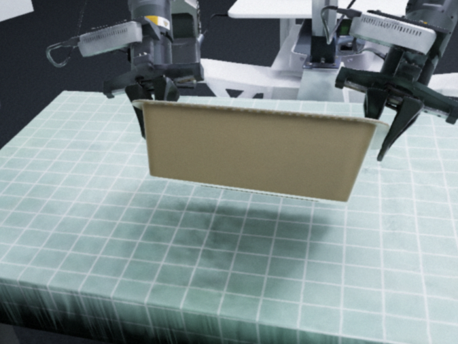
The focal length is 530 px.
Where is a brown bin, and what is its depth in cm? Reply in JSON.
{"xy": [197, 141], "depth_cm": 63.9}
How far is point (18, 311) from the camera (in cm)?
78.3
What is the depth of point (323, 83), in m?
1.166
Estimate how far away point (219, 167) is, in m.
0.636
